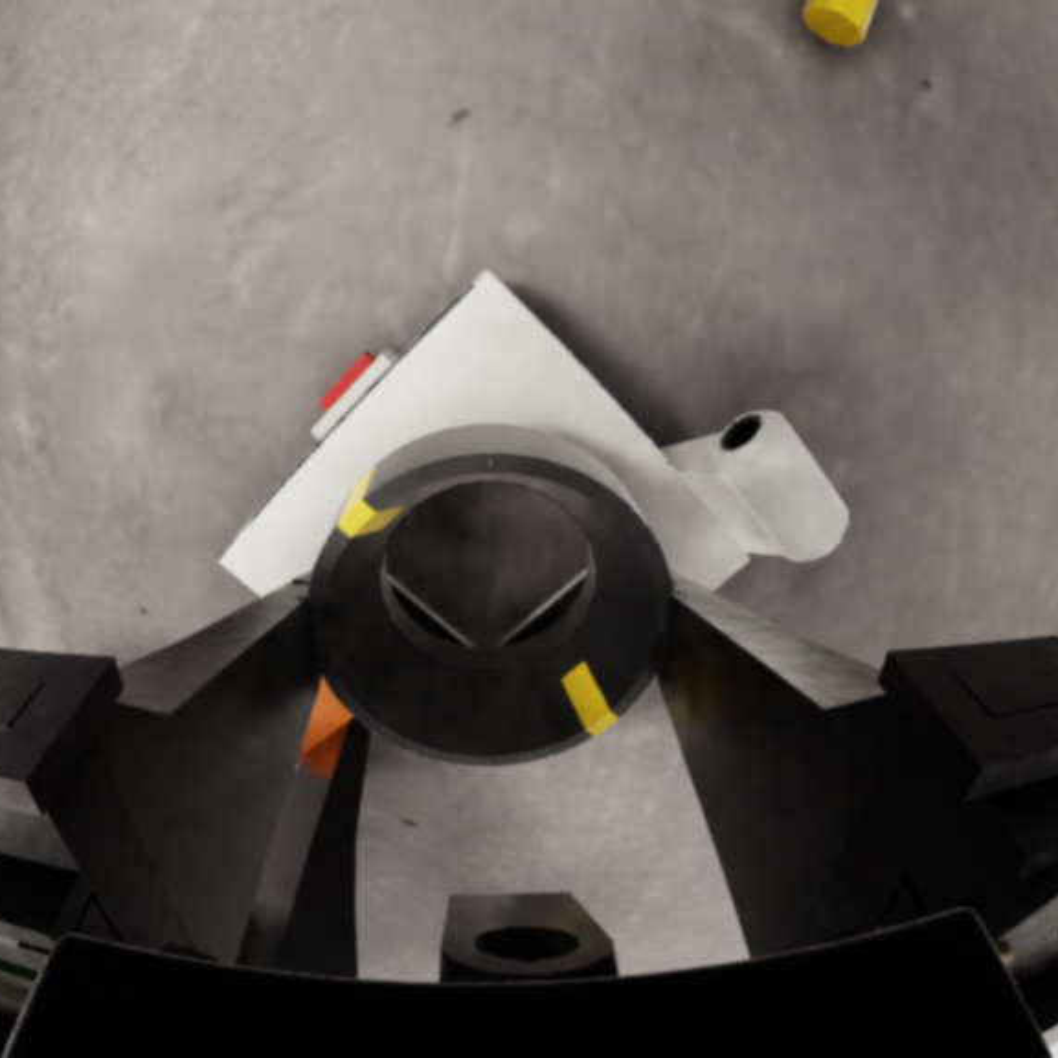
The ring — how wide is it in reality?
0.059 meters
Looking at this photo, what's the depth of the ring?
0.131 meters
